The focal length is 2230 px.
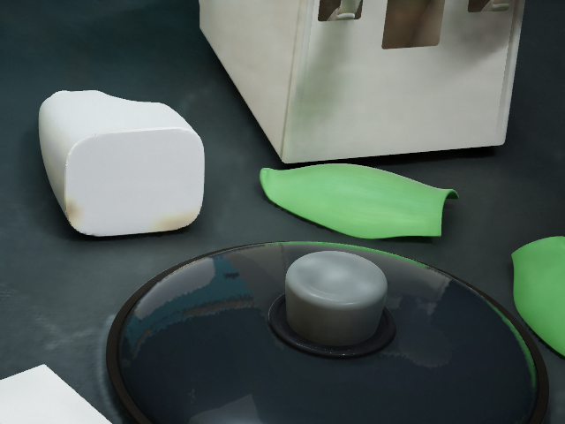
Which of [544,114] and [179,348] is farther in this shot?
[544,114]

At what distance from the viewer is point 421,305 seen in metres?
0.604

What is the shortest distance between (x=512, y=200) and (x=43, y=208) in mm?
143

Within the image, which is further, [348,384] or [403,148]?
[403,148]

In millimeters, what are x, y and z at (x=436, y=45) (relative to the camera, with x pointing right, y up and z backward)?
(47, 50, -675)

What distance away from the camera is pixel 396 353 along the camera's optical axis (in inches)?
22.88

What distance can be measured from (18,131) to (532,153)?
16.2 cm

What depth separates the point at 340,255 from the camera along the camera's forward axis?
0.590 meters

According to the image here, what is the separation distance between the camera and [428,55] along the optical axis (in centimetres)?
67.5

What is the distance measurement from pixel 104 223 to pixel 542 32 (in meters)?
0.213

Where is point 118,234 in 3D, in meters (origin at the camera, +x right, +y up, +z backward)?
(-0.047, -0.006, -0.643)

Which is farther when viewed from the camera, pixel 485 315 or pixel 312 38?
pixel 312 38

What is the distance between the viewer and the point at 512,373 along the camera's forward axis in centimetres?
58.7

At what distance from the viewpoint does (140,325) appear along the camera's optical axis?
592mm

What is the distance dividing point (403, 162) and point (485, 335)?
11.2 cm

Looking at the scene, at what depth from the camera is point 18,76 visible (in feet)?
2.371

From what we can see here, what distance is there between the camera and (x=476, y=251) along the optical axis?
0.656 meters
